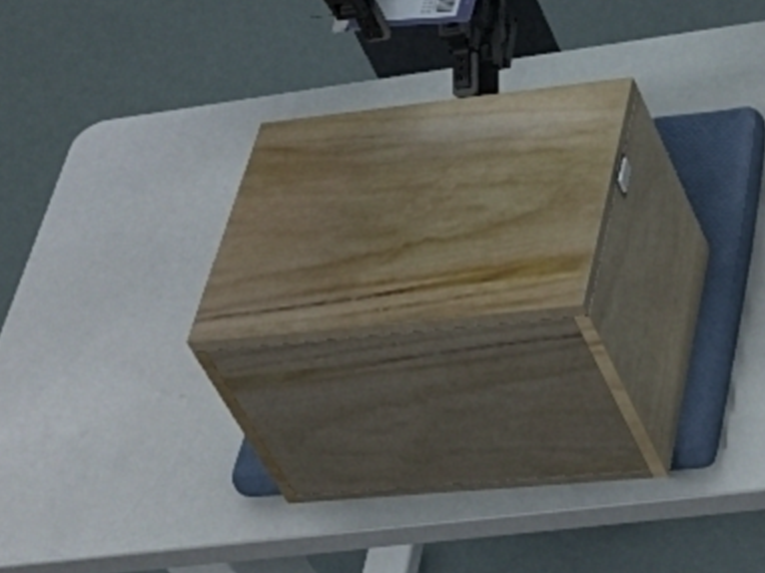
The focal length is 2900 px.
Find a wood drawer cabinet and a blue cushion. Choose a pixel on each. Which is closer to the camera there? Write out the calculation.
Wood drawer cabinet: pixel (409, 313), depth ≈ 227.5 cm
Blue cushion: pixel (713, 159), depth ≈ 259.9 cm
Compare the depths: 227.5 < 259.9
Closer: wood drawer cabinet
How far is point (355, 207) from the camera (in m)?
2.390
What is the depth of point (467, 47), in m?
2.486
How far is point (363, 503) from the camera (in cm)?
249.4
